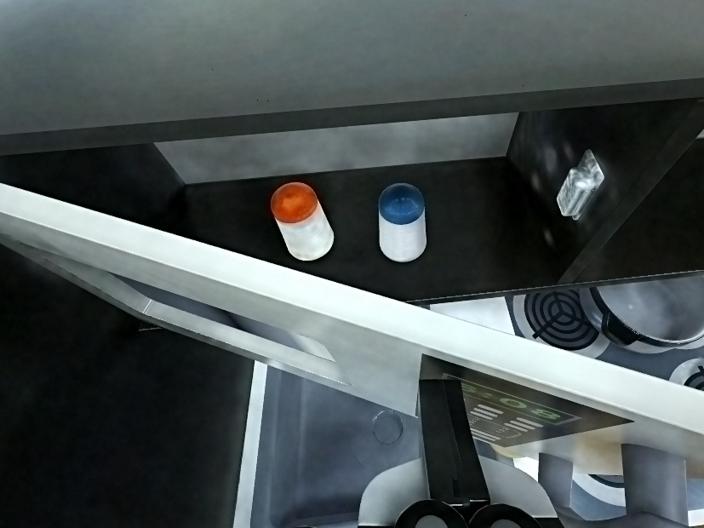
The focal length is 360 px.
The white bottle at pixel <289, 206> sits 21.9 cm from the camera.
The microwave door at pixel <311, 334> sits 11.1 cm from the camera.
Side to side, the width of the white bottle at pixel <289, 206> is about 3.0 cm.
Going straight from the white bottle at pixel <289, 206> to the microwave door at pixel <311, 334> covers 12.3 cm.
